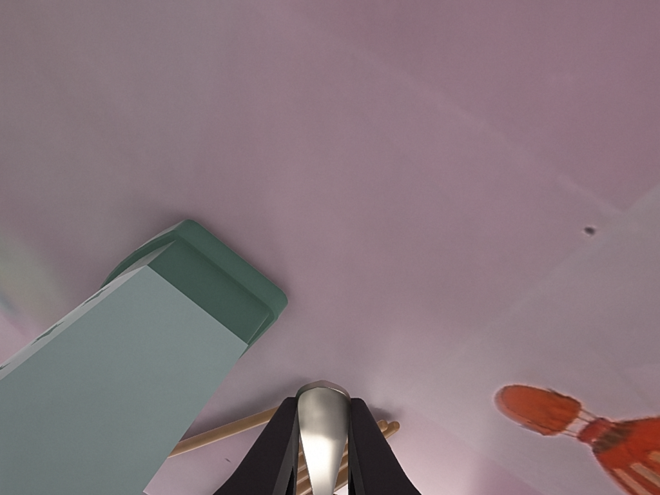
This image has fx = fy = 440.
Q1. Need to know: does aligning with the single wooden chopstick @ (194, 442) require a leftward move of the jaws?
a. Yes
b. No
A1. a

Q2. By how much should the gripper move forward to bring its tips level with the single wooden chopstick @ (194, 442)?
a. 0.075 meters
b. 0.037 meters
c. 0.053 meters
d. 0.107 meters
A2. d

